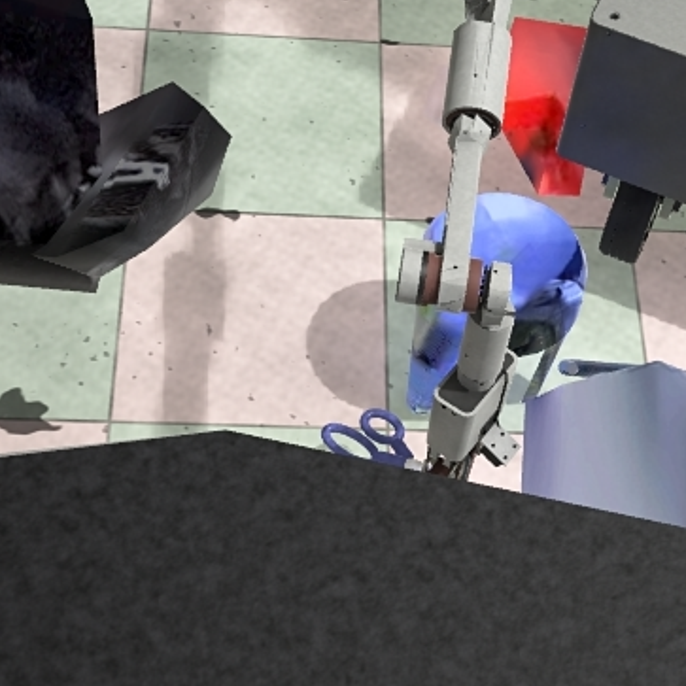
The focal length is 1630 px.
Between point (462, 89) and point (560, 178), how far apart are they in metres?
0.44

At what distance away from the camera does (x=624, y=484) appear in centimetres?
79.4

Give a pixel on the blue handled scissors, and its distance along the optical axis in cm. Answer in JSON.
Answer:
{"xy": [407, 460], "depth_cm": 162.9}

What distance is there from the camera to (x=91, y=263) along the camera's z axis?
5.021 ft

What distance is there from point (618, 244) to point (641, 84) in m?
0.26

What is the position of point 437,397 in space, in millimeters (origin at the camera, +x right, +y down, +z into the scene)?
(84, 48, 1439)

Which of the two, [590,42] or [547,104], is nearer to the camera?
[590,42]

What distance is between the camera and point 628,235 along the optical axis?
5.887 ft

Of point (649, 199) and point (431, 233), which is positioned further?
point (649, 199)

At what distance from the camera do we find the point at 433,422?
146.7cm

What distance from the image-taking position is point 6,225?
1498mm

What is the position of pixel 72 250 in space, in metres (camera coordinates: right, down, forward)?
(-0.241, -0.083, 1.472)

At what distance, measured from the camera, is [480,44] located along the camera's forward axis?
1.43 m

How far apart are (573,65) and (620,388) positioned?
115.3cm

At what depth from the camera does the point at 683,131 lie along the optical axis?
1628 mm

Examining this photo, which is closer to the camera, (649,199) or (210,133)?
(210,133)

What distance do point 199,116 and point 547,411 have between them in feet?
2.45

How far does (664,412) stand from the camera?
32.01 inches
